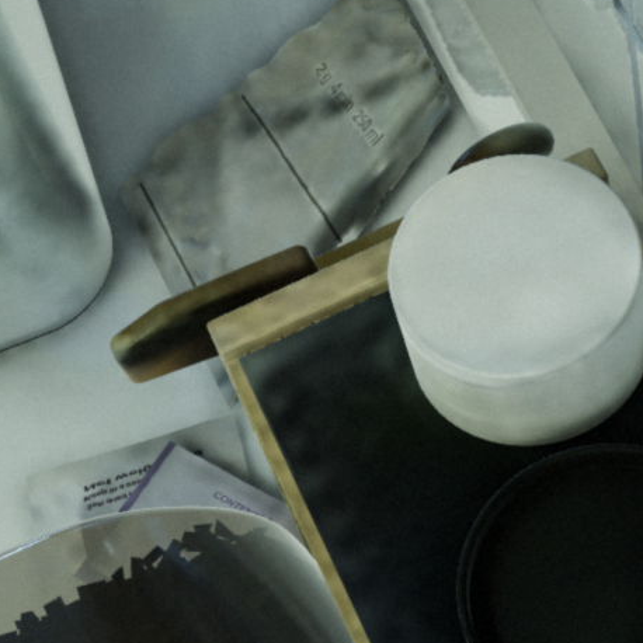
viewer distance to the black round lid seen at (565, 538):
0.62 metres
farther from camera (the white round container seen at (492, 240) vs the crumpled grey packaging seen at (305, 121)):
the crumpled grey packaging
distance from camera to the point at (444, 233):
0.63 metres
line length the point at (444, 233) to the crumpled grey packaging seen at (305, 121):
0.31 metres
